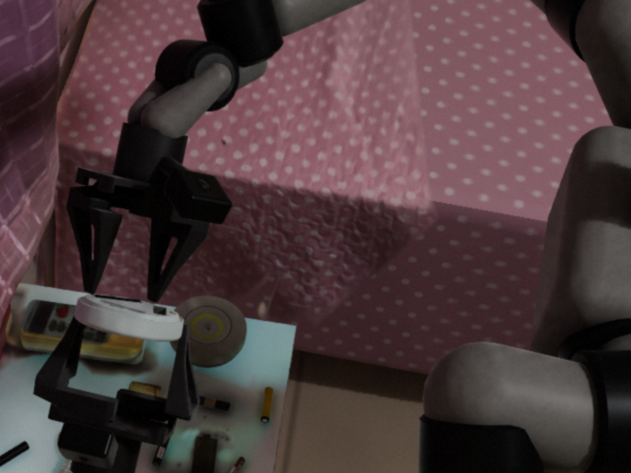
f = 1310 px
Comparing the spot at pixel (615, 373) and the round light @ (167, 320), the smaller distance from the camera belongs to the spot at pixel (615, 373).
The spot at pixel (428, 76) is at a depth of 2.11 m.
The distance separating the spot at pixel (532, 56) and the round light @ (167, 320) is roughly 1.25 m.
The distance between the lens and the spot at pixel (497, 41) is 2.19 m.
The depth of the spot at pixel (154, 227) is 1.16 m.
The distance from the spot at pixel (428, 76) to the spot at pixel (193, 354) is 0.79 m.
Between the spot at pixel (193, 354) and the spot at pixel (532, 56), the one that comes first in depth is the spot at pixel (193, 354).
